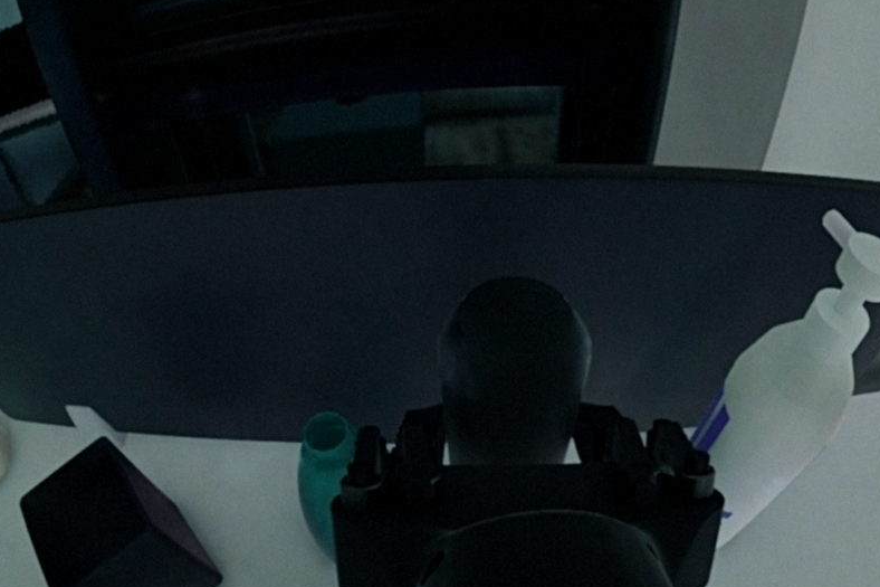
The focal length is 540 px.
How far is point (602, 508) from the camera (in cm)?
11.1
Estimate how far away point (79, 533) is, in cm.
30.9
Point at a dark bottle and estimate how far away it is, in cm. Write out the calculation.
Position in the image: (512, 410)
Opposite edges: (438, 370), (588, 370)
Size in pixels = 588 − 438 = 150 px
Real size ≈ 4.8 cm
Distance from the camera = focal length × real size / size in pixels = 540 × 4.8 / 150 = 17.3 cm
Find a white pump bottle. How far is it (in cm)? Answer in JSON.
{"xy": [758, 400], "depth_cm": 23.2}
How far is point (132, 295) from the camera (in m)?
0.282
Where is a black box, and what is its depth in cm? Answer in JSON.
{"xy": [118, 520], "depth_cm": 33.6}
